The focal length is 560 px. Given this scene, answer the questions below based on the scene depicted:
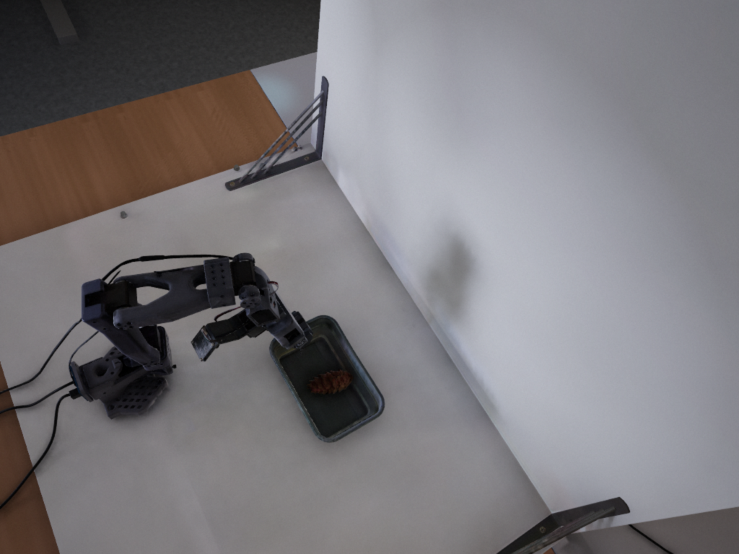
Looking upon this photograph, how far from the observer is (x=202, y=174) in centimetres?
103.0

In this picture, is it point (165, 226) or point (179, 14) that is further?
point (179, 14)

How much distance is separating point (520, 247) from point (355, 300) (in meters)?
0.366

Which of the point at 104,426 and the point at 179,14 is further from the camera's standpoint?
the point at 179,14

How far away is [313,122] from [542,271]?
0.534 metres

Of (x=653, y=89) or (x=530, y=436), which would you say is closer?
(x=653, y=89)

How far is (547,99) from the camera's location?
1.664 ft

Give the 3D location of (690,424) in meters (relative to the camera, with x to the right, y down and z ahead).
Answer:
(0.294, 0.135, 0.510)

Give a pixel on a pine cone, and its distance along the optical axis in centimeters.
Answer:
(320,384), 80.9 centimeters

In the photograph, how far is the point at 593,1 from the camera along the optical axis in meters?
0.428

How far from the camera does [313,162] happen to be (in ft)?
3.469

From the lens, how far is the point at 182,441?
78.5 centimetres

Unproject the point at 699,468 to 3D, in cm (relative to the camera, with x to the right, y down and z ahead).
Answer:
(31.0, 18.0, 52.1)

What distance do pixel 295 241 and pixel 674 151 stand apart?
658 millimetres

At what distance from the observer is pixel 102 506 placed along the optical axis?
73.3cm

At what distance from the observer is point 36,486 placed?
749mm

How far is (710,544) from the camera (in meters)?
0.838

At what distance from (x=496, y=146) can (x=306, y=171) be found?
52.0 cm
